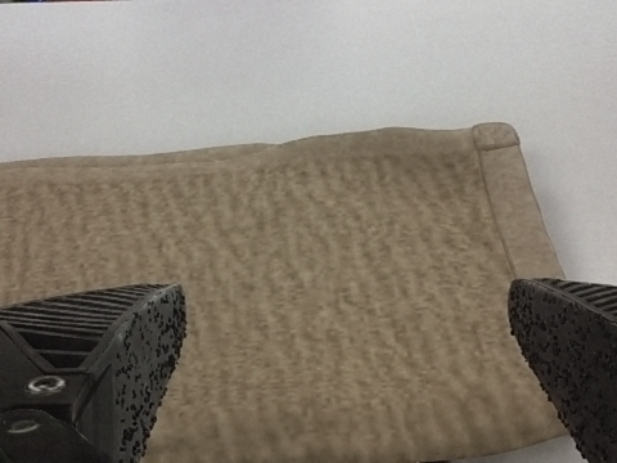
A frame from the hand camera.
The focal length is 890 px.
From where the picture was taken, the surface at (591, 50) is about 46.0 cm away.
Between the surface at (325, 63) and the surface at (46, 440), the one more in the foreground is the surface at (46, 440).
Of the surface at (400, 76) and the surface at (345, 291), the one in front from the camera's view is the surface at (345, 291).
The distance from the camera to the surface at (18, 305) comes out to 14.8 cm.
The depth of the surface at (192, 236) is 35.1 cm.
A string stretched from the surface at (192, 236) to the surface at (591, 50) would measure 23.9 cm.
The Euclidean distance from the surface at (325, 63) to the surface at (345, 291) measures 17.3 cm.
